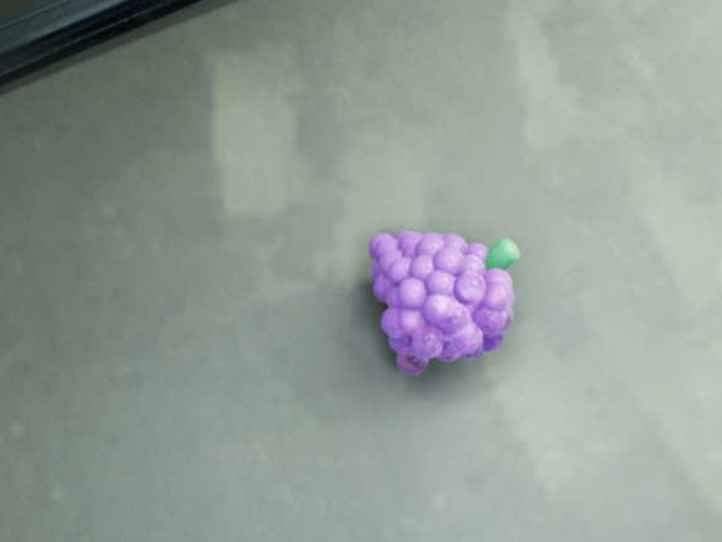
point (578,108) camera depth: 0.355 m
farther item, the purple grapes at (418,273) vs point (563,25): point (563,25)
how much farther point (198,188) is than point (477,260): 0.074 m
